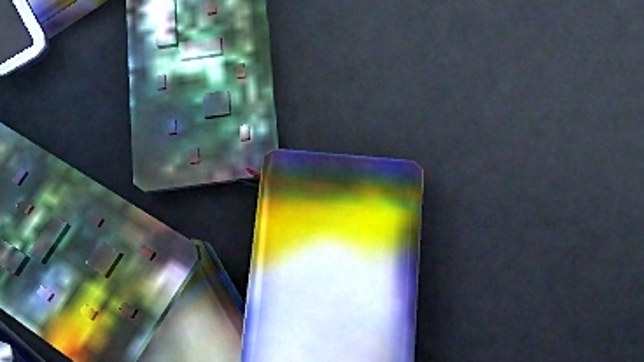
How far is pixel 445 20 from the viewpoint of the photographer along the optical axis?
0.136 m

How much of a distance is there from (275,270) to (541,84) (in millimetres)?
39

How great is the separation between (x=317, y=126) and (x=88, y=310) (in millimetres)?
36

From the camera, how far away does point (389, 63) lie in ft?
0.449

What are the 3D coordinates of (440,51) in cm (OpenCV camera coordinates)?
(1.4, -1.6, 13.5)

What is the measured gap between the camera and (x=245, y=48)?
0.458 feet

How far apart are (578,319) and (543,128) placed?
0.89 inches

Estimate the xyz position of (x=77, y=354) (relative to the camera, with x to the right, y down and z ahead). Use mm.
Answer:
(-27, 20, 125)

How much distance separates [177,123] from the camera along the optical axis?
13.8 centimetres

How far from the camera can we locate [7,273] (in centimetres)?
13.2

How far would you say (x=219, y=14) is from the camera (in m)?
0.142

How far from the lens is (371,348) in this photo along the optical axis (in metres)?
0.117

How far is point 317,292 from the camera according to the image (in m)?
0.119

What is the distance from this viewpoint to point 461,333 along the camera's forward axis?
126 millimetres

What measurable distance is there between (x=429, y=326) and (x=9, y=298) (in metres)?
0.049

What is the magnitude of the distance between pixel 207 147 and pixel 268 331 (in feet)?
0.096

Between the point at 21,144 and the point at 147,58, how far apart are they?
1.9 cm

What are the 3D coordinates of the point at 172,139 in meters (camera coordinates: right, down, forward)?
(-0.019, -0.005, 0.138)
